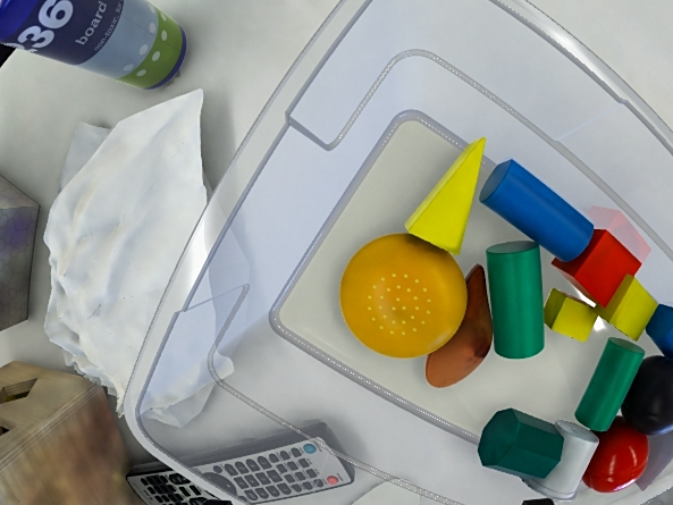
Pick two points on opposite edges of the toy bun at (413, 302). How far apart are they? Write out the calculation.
Physical span ~ 6.9 cm
Edges: (345, 268), (459, 325)
Span in pixels = sqrt((459 - 345)**2 + (325 - 268)**2) = 127 px
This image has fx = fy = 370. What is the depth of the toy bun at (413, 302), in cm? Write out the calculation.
Distance from the camera = focal length * physical span / span in pixels = 370 * 6.9 / 127 = 20.1 cm
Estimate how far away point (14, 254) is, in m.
0.197
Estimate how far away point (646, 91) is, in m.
0.194
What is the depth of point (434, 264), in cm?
18.8
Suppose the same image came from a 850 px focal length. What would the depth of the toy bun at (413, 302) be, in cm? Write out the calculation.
Distance from the camera = focal length * physical span / span in pixels = 850 * 6.9 / 127 = 46.2 cm
